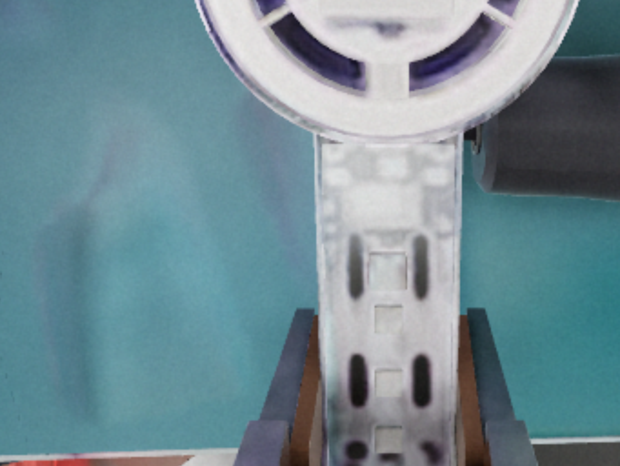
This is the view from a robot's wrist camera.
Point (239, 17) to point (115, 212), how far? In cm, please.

15.7cm.

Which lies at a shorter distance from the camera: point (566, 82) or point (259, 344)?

Point (566, 82).

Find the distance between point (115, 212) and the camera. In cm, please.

29.0cm.

